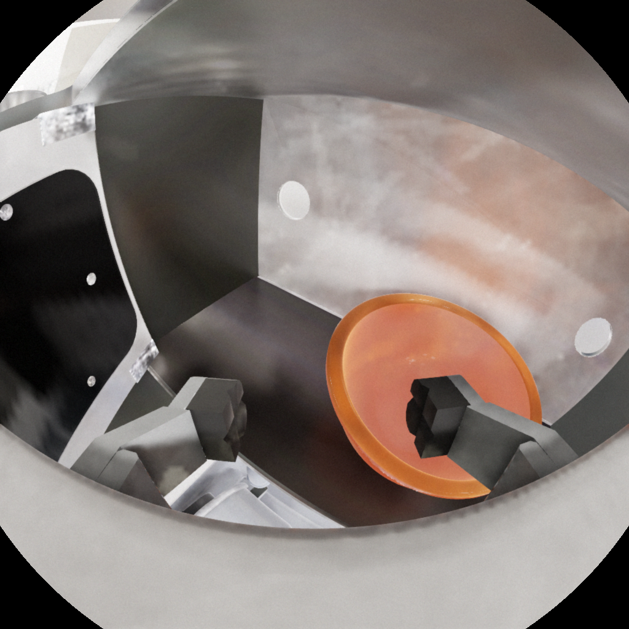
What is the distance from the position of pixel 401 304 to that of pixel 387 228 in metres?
0.047

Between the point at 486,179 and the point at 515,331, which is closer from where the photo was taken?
the point at 486,179

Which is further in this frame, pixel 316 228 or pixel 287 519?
pixel 287 519

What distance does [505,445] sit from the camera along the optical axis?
0.141 feet

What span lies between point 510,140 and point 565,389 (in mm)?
163

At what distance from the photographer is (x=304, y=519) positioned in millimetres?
289

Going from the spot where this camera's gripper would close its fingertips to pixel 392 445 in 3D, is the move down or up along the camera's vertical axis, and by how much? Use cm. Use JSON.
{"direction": "down", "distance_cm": 4.4}

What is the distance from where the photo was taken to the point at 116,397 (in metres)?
0.113

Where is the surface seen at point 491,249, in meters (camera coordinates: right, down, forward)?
(0.096, -0.035, 0.116)

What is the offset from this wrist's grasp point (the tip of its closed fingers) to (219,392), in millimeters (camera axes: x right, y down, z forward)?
(-28, -5, -13)

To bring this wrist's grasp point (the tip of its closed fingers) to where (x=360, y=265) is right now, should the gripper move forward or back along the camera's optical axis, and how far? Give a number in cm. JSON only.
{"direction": "forward", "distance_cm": 9.7}

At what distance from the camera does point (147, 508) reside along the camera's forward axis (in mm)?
21

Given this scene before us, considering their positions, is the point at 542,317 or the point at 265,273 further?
the point at 265,273

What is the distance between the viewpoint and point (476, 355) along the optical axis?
0.133 metres

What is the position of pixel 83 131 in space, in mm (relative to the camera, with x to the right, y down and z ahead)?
(-93, -73, 56)

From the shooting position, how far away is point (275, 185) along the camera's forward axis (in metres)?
0.173

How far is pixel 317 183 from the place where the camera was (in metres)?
0.155

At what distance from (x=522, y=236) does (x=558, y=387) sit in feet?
0.365

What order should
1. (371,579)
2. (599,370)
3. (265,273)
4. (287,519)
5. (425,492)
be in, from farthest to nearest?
(287,519)
(265,273)
(599,370)
(425,492)
(371,579)

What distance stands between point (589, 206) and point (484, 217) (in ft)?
0.205

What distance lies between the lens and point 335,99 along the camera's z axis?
0.116 meters

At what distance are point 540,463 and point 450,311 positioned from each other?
116mm

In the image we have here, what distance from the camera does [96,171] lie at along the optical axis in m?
0.072

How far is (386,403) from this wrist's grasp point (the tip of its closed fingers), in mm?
81

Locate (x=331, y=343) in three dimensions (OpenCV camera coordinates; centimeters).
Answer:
(0.7, 1.2, 10.5)

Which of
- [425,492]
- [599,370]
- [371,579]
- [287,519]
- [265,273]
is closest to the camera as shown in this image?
[371,579]

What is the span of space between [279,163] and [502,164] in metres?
0.140
